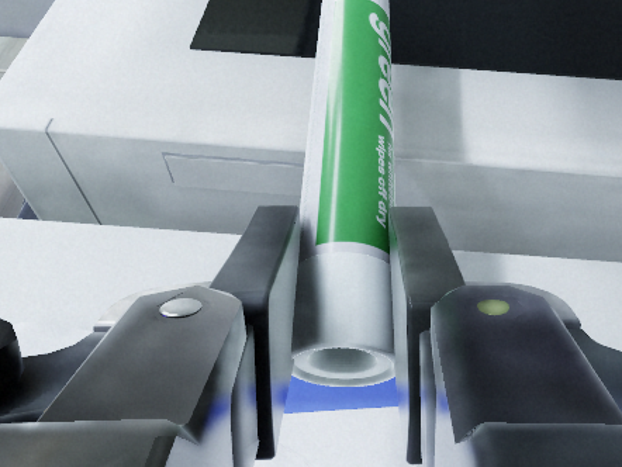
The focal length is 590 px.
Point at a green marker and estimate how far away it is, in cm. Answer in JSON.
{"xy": [353, 206], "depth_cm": 9.6}
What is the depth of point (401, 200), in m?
0.17
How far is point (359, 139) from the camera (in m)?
0.11
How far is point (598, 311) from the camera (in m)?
0.14
